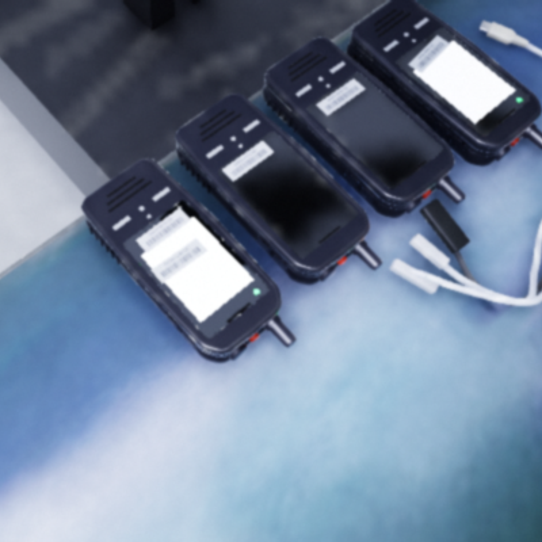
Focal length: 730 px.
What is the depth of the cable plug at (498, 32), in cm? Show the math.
Physical span ≈ 3.3 cm
Edge pixels: (481, 25), (526, 44)
Span in pixels = sqrt((526 - 481)^2 + (44 - 25)^2) = 49 px
Depth = focal length * physical span / span in pixels = 730 * 3.3 / 49 = 49.2 cm
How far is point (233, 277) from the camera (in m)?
0.399
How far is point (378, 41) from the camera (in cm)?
46.8
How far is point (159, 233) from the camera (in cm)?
40.9
